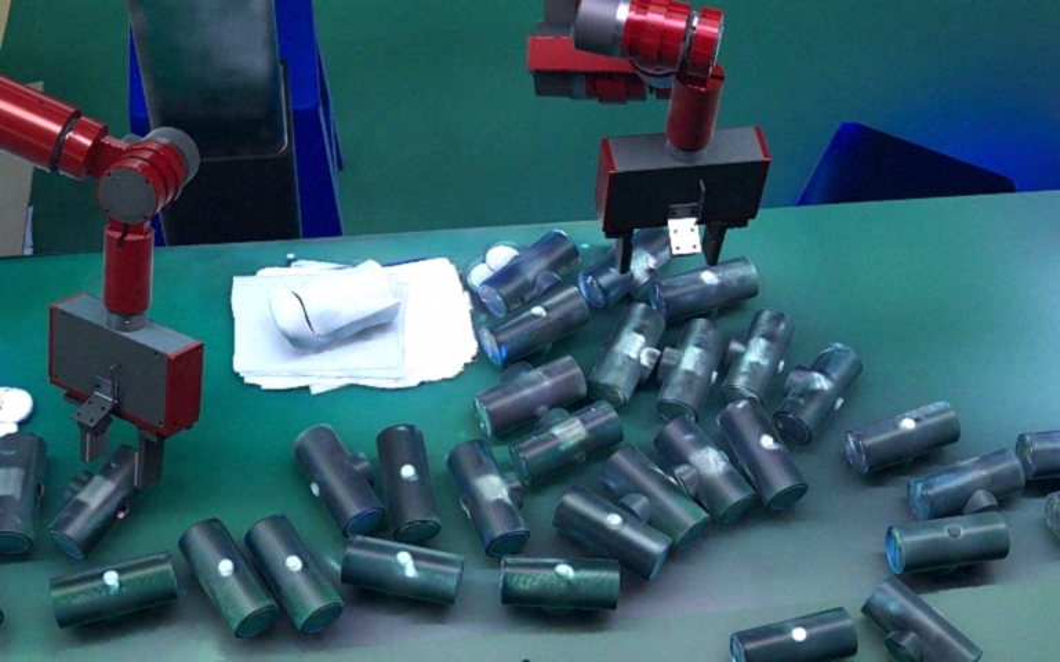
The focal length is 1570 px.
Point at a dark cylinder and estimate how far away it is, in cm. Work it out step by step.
Location: (799, 408)
Opposite edges: (791, 372), (837, 409)
Apparent size = sqrt((837 - 791)^2 + (409 - 372)^2) = 59 px
Physical size: about 6.1 cm
Distance from the camera = focal length * physical size / apparent size = 1570 * 6.1 / 59 = 162.3 cm
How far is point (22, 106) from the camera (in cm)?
139.7
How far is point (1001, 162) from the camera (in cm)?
292.5
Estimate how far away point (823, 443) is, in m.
1.627
